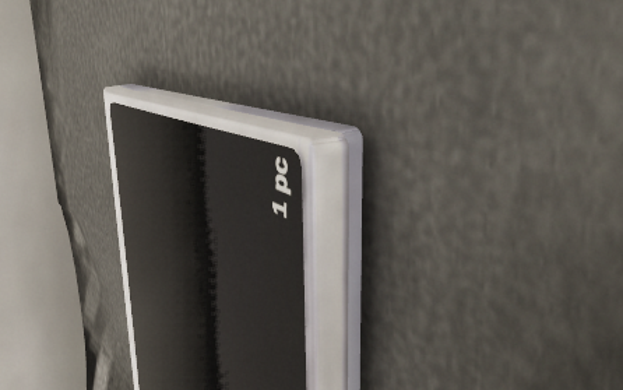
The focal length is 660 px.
range to the spot at pixel x=249, y=172: 16.1 centimeters
distance from camera to the spot at pixel x=386, y=161: 15.4 centimeters
far object the spot at pixel x=136, y=326 vs the spot at pixel x=449, y=35: the spot at pixel x=136, y=326
the spot at pixel x=412, y=224 distance from viewpoint: 15.2 centimeters
the spot at pixel x=129, y=144 camera distance: 21.1 centimeters
the spot at pixel x=341, y=229 depth (from camera): 15.2 centimeters
spatial distance the spot at pixel x=412, y=224 to the spot at pixel x=136, y=326: 13.1 centimeters
real distance the spot at pixel x=449, y=35 to the spot at pixel x=341, y=229: 4.7 centimeters
